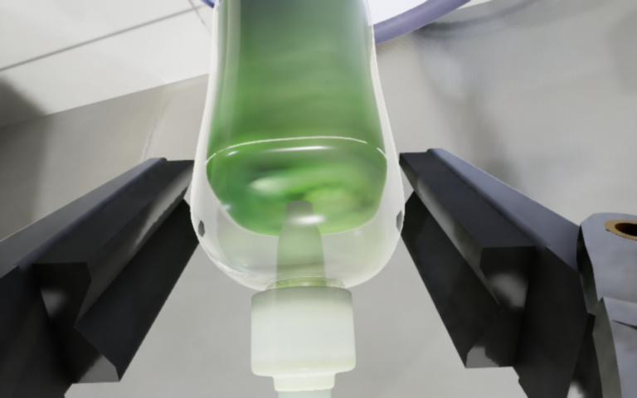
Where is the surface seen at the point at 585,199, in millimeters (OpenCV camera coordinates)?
(222, 0, 324)

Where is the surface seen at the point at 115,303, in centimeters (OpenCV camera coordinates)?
(-3.5, 1.8, 6.7)

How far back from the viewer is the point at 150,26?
0.549 metres

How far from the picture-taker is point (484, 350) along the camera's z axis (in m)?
0.060

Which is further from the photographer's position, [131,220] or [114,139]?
[114,139]

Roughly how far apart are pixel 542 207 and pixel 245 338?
336 millimetres

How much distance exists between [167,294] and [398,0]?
22.3 cm

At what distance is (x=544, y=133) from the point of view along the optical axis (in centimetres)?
36.9

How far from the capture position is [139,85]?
645 mm

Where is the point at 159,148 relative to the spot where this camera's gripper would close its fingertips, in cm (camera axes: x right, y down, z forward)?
(-22.0, -6.8, 44.0)

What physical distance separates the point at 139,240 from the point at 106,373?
2.4 centimetres

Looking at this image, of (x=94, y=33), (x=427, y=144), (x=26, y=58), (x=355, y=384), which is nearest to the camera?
(x=355, y=384)

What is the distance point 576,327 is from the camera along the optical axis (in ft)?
0.151

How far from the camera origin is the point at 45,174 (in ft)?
2.013

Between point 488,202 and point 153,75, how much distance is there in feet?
2.168

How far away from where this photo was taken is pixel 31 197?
0.591 m

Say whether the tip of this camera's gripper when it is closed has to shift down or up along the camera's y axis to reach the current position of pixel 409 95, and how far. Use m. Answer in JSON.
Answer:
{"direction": "up", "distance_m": 0.117}

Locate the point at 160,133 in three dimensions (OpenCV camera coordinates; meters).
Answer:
(-0.231, -0.095, 0.570)

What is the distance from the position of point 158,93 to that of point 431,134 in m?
0.452

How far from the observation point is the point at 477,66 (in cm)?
44.0

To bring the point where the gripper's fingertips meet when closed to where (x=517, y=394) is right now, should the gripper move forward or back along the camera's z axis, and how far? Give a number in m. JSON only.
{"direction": "forward", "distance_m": 0.158}

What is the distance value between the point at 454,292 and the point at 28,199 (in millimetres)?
699

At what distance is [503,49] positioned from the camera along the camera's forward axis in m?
0.441

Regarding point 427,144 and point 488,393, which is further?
point 427,144

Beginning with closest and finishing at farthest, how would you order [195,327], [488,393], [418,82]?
[488,393], [195,327], [418,82]

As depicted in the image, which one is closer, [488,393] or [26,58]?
[488,393]

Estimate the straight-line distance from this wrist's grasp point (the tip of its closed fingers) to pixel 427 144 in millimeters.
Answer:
322
